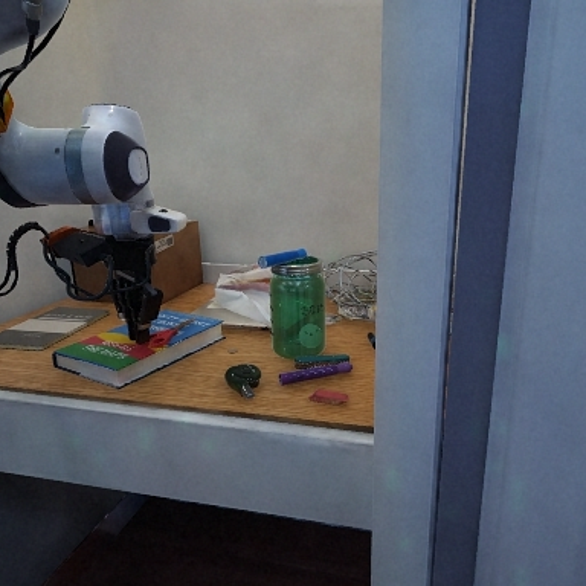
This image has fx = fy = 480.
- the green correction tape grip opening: 5.6 centimetres
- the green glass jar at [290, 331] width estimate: 9.1 centimetres
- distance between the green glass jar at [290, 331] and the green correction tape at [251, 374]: 10.4 centimetres
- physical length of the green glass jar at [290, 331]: 13.6 centimetres
